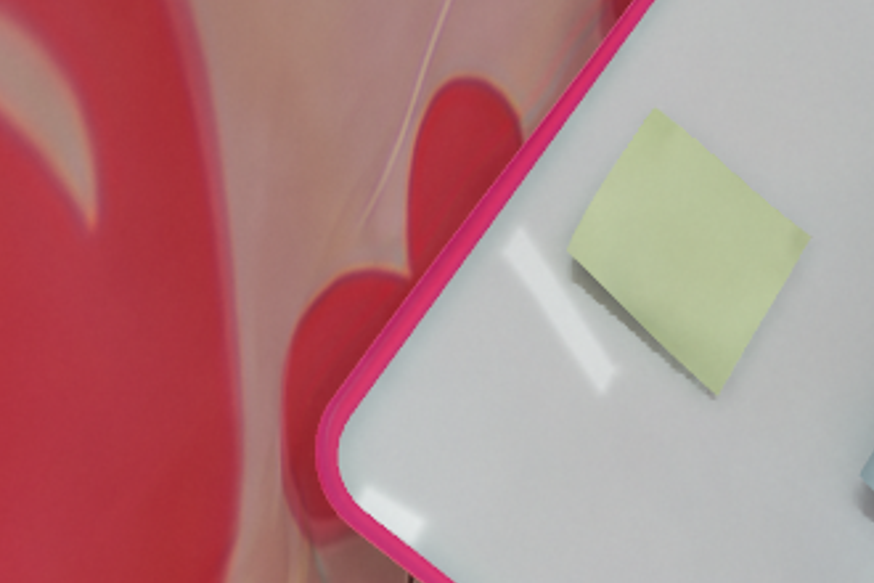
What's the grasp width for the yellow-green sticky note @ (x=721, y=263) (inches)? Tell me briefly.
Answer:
3.0 inches, roughly.
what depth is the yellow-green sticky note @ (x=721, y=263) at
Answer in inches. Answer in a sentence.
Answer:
I'd estimate 14.4 inches.
